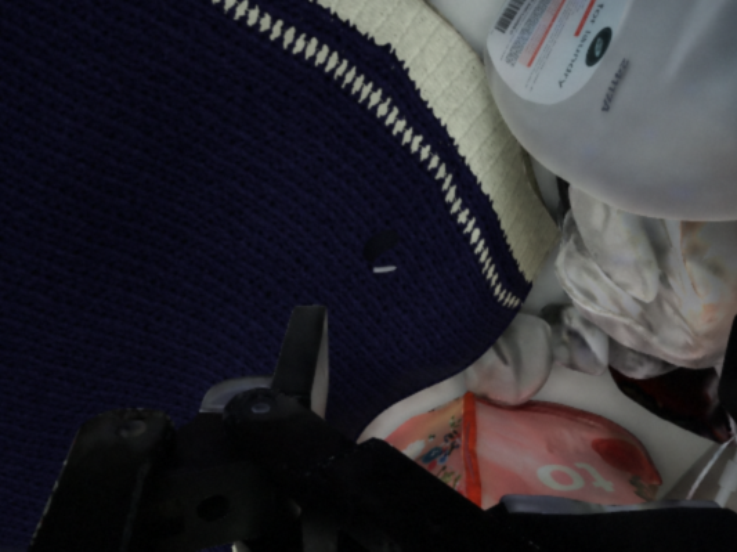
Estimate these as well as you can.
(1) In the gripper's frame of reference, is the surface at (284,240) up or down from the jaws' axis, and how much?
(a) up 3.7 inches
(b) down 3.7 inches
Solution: (b) down 3.7 inches
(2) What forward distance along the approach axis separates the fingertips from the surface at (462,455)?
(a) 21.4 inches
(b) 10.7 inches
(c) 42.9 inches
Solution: (b) 10.7 inches
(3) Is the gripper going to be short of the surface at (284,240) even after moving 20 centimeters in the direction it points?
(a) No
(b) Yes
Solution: (b) Yes
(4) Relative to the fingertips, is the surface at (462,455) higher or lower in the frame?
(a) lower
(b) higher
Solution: (a) lower
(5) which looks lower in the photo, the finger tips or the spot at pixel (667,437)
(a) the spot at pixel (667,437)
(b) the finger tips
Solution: (a) the spot at pixel (667,437)
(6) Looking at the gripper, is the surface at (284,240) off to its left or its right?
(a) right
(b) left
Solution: (b) left
